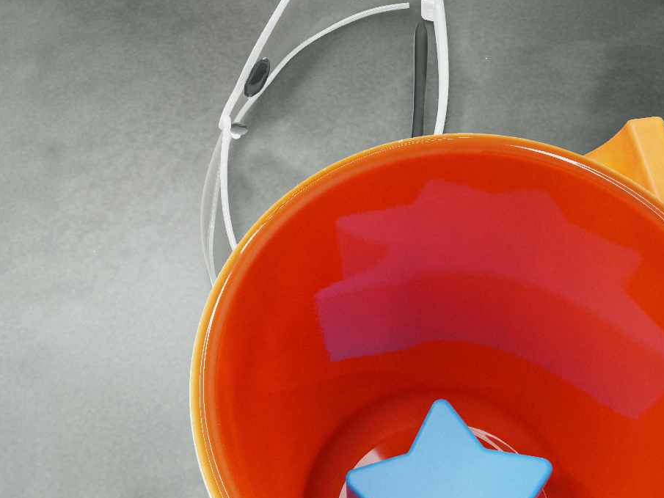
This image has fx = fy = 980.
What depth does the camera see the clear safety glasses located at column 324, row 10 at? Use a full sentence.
Looking through the camera, the clear safety glasses located at column 324, row 10 are about 12.7 in away.
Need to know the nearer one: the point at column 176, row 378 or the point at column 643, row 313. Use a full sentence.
Comparing how far the point at column 176, row 378 and the point at column 643, row 313 are from the camera, the nearer is the point at column 643, row 313.
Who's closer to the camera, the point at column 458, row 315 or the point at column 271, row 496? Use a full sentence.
Looking at the point at column 458, row 315 and the point at column 271, row 496, the camera sits closer to the point at column 271, row 496.
